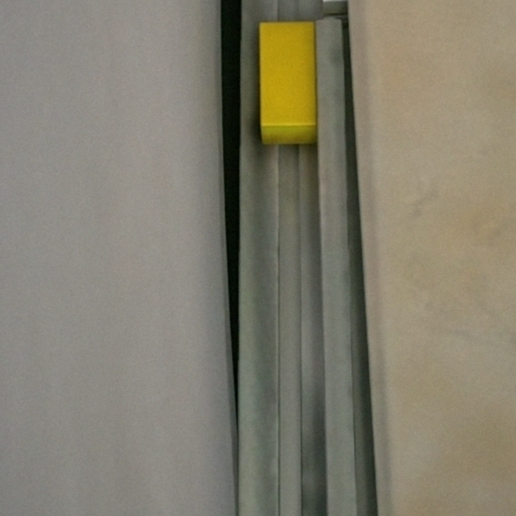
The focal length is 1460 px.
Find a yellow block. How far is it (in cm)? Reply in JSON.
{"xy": [297, 117], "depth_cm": 57.4}
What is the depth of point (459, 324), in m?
0.529
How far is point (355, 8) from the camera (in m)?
0.571
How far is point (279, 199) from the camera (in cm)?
58.9
